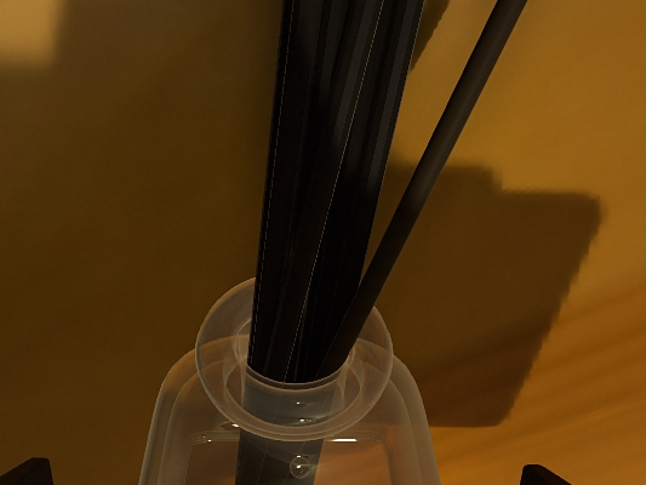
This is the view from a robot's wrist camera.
Measured from the camera, the spot at pixel 261,298 is 79mm away.
From where the picture was taken, the black reed at 301,32 is about 64mm away.
When the spot at pixel 536,484 and the spot at pixel 278,206 are compared by camera distance, the farther is the spot at pixel 536,484.
Along the camera's viewing axis, the spot at pixel 330,102 is 67mm out.
